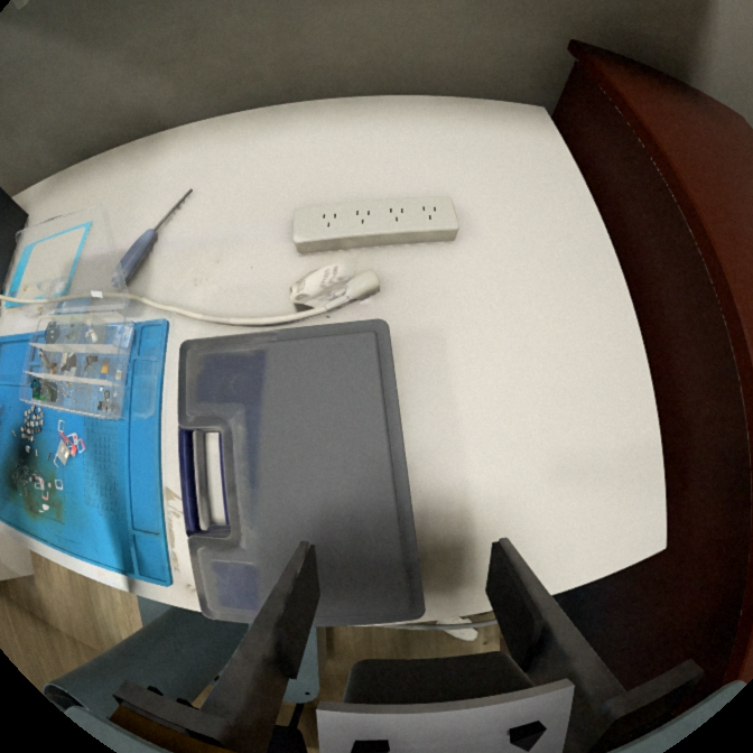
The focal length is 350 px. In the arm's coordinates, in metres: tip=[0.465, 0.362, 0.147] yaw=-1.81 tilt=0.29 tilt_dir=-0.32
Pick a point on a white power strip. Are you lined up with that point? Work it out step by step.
White power strip: pixel (364, 221)
Where the gripper would land: (394, 519)
Gap right in the image ≈ -0.028 m
Gap up in the image ≈ 0.281 m
Image right, in the arm's axes = (cos(yaw), sin(yaw)) = (cos(-1.81), sin(-1.81)) = (-0.237, -0.972)
Image up, in the arm's axes = (-sin(yaw), cos(yaw)) = (0.972, -0.237)
Move = gap right * image right + gap up * image up = -0.028 * (-0.237, -0.972) + 0.281 * (0.972, -0.237) = (0.280, -0.039) m
Goal = tip + move = (0.465, 0.362) + (0.280, -0.039) = (0.745, 0.323) m
Distance to move = sqrt(0.280^2 + (-0.039)^2) = 0.283 m
Lined up (within 0.02 m)? 0.283 >= 0.02, so no
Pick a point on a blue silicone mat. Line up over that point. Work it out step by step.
Blue silicone mat: pixel (94, 499)
Where the gripper would land: (394, 519)
Gap right in the image ≈ -0.344 m
Gap up in the image ≈ -0.041 m (measured parallel to the ground, though from here the point appears above the landing spot)
Image right, in the arm's axes = (cos(yaw), sin(yaw)) = (cos(-1.81), sin(-1.81)) = (-0.237, -0.972)
Image up, in the arm's axes = (-sin(yaw), cos(yaw)) = (0.972, -0.237)
Move = gap right * image right + gap up * image up = -0.344 * (-0.237, -0.972) + (-0.041) * (0.972, -0.237) = (0.042, 0.344) m
Goal = tip + move = (0.465, 0.362) + (0.042, 0.344) = (0.507, 0.706) m
Distance to move = sqrt(0.042^2 + 0.344^2) = 0.347 m
Lined up already (within 0.02 m)? 0.347 >= 0.02, so no
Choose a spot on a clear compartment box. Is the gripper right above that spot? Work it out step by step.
Clear compartment box: pixel (101, 341)
Where the gripper would land: (394, 519)
Gap right in the image ≈ -0.337 m
Gap up in the image ≈ 0.145 m
Image right, in the arm's axes = (cos(yaw), sin(yaw)) = (cos(-1.81), sin(-1.81)) = (-0.237, -0.972)
Image up, in the arm's axes = (-sin(yaw), cos(yaw)) = (0.972, -0.237)
Move = gap right * image right + gap up * image up = -0.337 * (-0.237, -0.972) + 0.145 * (0.972, -0.237) = (0.221, 0.293) m
Goal = tip + move = (0.465, 0.362) + (0.221, 0.293) = (0.686, 0.655) m
Distance to move = sqrt(0.221^2 + 0.293^2) = 0.367 m
Lined up (within 0.02 m)? 0.367 >= 0.02, so no
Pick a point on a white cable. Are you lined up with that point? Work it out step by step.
White cable: pixel (356, 285)
Where the gripper would land: (394, 519)
Gap right in the image ≈ -0.034 m
Gap up in the image ≈ 0.208 m
Image right, in the arm's axes = (cos(yaw), sin(yaw)) = (cos(-1.81), sin(-1.81)) = (-0.237, -0.972)
Image up, in the arm's axes = (-sin(yaw), cos(yaw)) = (0.972, -0.237)
Move = gap right * image right + gap up * image up = -0.034 * (-0.237, -0.972) + 0.208 * (0.972, -0.237) = (0.210, -0.016) m
Goal = tip + move = (0.465, 0.362) + (0.210, -0.016) = (0.675, 0.346) m
Distance to move = sqrt(0.210^2 + (-0.016)^2) = 0.211 m
Lined up (within 0.02 m)? 0.211 >= 0.02, so no
